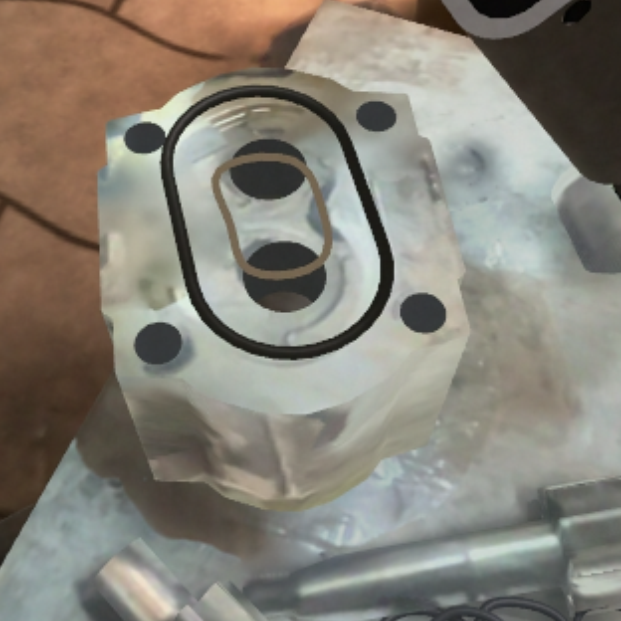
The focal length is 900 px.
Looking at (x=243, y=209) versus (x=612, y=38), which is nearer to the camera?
(x=612, y=38)

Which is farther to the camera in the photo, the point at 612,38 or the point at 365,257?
the point at 365,257

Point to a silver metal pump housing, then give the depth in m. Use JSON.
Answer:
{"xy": [309, 414], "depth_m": 0.228}

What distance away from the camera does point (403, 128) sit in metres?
0.27

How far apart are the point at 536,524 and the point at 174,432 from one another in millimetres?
119

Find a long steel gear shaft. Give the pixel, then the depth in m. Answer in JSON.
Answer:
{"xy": [446, 570], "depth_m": 0.281}

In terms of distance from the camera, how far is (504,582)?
0.920ft

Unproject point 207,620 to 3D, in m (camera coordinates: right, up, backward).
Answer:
(-0.029, -0.088, -0.257)

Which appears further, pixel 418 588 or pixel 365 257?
pixel 418 588

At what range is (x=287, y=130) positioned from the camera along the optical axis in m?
0.27

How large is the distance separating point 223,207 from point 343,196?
35mm

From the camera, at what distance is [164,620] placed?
0.26 m

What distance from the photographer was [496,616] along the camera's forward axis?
0.27 metres

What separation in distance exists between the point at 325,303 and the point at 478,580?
0.342ft

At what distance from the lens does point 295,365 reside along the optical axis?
0.23 metres

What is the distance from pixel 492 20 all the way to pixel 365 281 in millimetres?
106

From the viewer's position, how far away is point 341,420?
0.24m

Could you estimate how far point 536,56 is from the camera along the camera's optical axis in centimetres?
15.4

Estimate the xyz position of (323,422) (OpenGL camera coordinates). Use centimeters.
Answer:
(0.3, -2.9, -23.6)

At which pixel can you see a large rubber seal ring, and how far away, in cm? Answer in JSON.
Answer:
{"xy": [180, 130], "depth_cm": 26.8}
